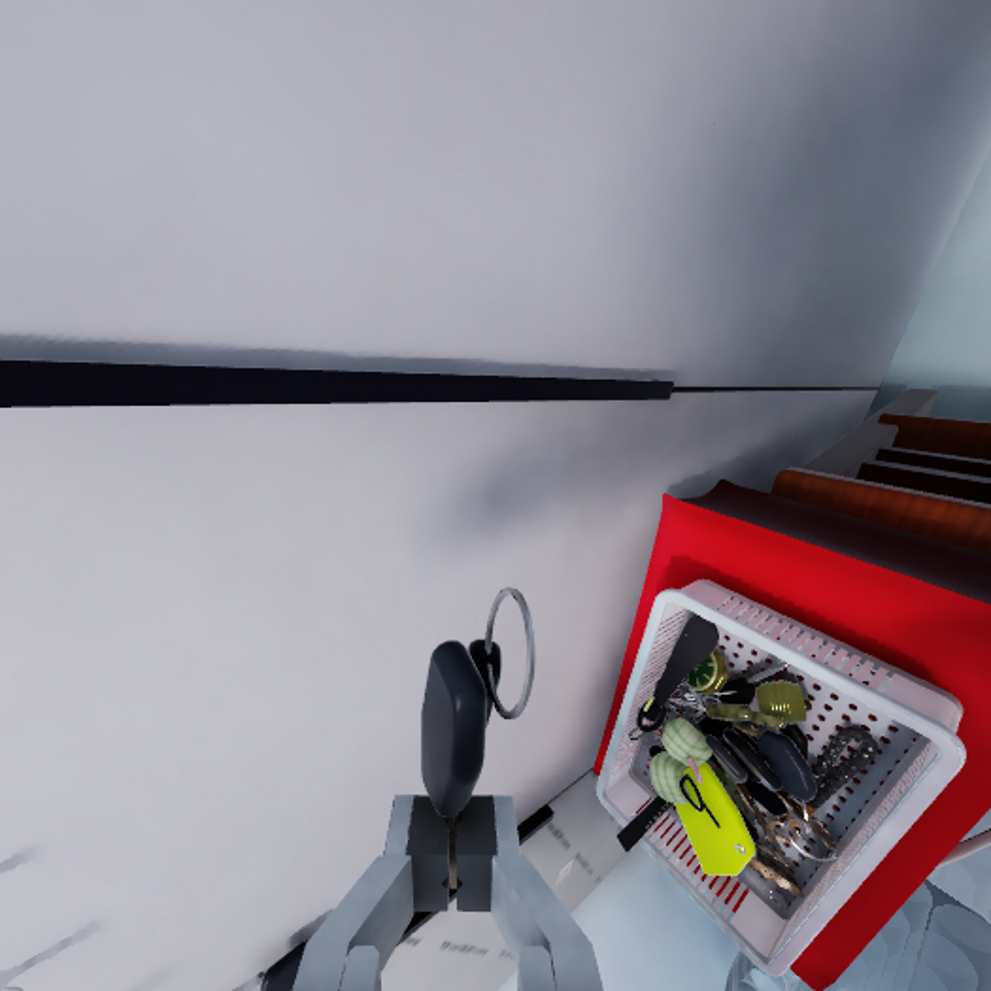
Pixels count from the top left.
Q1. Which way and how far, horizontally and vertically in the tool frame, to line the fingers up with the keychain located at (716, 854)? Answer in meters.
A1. 0.192 to the right / 0.214 down

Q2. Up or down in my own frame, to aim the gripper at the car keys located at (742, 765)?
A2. down

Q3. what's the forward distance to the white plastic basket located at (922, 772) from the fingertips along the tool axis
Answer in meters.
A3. 0.072

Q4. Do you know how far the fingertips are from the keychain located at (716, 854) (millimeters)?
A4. 323

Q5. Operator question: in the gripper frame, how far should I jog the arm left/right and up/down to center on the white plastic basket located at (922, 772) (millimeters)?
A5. 224 to the right / 62 down

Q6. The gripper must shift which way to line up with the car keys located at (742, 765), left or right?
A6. right

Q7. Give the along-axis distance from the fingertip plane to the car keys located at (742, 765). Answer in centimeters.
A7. 15.0

